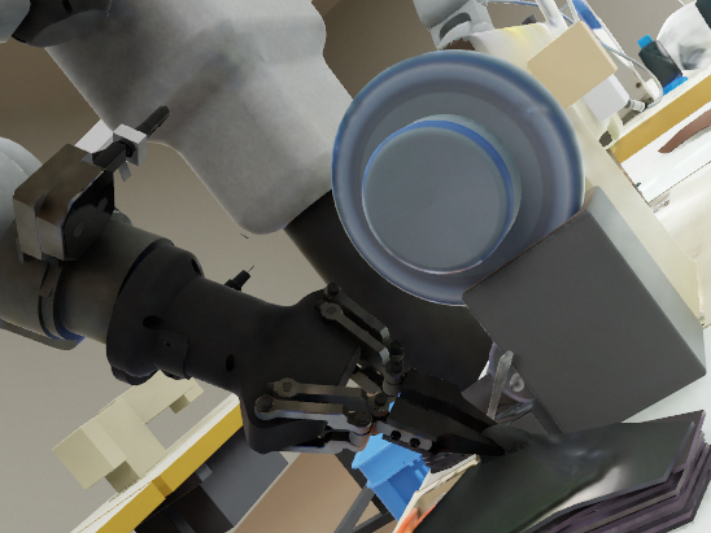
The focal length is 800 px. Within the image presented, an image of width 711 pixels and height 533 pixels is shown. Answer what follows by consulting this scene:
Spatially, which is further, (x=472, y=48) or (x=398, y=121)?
(x=472, y=48)

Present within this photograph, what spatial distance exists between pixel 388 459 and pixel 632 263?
110.9 centimetres

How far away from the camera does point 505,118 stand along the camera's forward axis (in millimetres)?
397

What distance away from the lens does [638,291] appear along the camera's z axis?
0.393 meters

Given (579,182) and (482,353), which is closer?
(579,182)

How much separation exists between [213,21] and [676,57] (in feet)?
3.486

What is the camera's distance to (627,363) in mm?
406

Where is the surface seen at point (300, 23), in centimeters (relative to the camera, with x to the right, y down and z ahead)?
(-6.5, -29.8, 100.2)

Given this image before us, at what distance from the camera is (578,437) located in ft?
1.207

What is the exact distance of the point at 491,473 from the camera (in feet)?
1.305

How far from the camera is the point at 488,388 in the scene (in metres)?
0.591

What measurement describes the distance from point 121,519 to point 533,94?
70.17 inches

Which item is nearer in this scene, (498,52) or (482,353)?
(498,52)

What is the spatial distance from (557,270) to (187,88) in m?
0.583

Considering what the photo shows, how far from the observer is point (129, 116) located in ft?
2.955

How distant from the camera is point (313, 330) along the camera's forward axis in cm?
41.8

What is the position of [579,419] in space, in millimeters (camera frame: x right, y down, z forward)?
(121, 83, 425)

